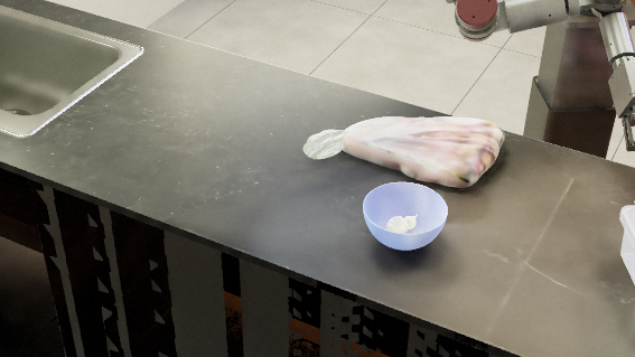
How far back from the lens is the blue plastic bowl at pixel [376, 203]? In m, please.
1.77 m.

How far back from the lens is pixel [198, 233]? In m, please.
1.76 m.

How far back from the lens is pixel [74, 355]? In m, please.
2.27 m.

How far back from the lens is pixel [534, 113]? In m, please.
2.26 m.

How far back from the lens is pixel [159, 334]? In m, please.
2.56 m.

